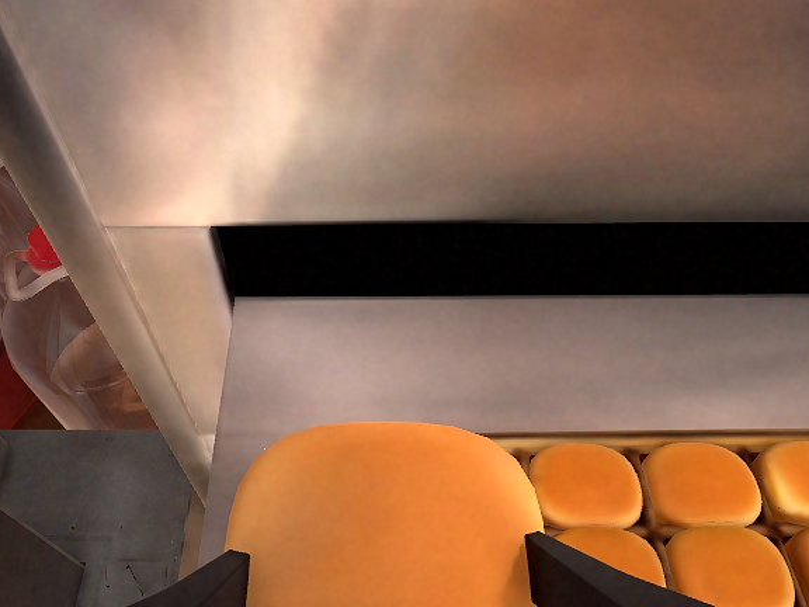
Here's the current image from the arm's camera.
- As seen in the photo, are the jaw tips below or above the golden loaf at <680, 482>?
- below
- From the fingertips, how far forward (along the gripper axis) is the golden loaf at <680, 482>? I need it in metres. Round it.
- approx. 0.21 m
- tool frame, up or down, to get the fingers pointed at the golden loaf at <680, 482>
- down
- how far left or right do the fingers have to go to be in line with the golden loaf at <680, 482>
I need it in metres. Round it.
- 0.17 m right
